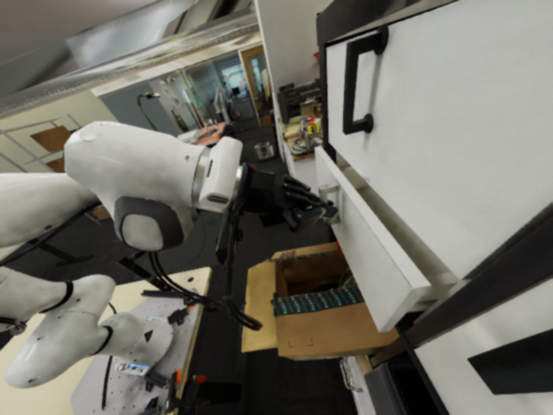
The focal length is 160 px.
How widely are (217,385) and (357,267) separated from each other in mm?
1105

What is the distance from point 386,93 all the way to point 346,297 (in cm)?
39.6

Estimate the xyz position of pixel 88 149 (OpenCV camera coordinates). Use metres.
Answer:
(-0.189, -0.059, 0.161)

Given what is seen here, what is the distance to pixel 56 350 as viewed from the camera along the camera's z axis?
0.378 meters

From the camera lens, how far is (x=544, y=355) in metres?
0.067

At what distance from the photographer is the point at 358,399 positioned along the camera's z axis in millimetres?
730

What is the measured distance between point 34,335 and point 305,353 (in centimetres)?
63.9

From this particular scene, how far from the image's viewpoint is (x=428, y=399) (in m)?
0.387

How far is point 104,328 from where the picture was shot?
0.479m

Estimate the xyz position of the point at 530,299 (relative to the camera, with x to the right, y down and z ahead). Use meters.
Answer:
(0.140, 0.051, 0.088)

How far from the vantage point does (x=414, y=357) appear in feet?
0.707

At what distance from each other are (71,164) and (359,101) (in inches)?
13.31

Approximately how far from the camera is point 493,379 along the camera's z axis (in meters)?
0.090

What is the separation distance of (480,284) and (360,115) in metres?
0.209

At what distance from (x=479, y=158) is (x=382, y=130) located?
100 mm

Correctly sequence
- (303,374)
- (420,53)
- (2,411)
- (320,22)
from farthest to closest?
(303,374) → (2,411) → (320,22) → (420,53)

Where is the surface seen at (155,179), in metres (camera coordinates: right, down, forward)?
(-0.136, -0.032, 0.181)

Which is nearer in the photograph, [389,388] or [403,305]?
[403,305]

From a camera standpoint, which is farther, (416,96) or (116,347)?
(116,347)

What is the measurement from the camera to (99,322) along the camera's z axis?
0.843 metres

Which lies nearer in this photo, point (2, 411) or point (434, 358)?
point (434, 358)

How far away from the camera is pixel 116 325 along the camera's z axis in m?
0.507

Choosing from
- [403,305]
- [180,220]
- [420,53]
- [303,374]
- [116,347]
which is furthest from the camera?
[303,374]
